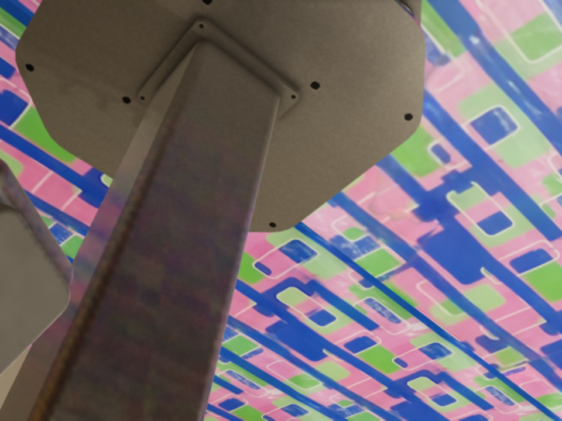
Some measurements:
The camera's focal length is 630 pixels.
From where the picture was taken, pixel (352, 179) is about 101.0 cm away.
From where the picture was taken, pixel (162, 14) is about 85.2 cm away.
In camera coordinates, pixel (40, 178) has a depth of 170.4 cm.
